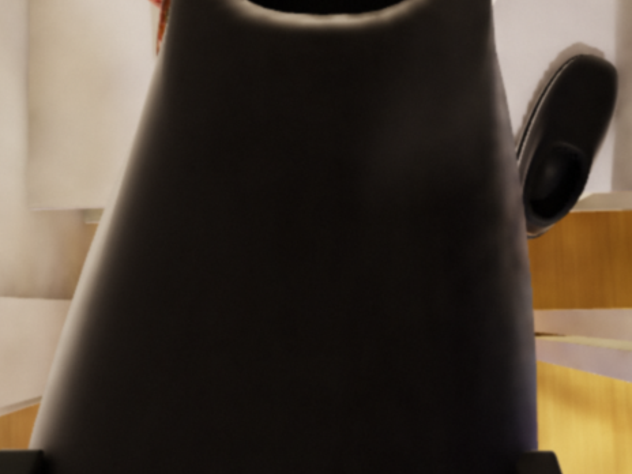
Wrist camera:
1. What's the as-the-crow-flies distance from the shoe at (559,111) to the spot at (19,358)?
65.8 cm
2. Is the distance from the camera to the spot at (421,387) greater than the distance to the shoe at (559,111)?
No
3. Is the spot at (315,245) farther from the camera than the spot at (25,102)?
No
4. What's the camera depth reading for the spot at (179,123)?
14.1 cm
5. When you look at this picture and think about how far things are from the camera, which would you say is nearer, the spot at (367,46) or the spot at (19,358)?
The spot at (367,46)
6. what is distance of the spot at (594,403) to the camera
134.4 cm
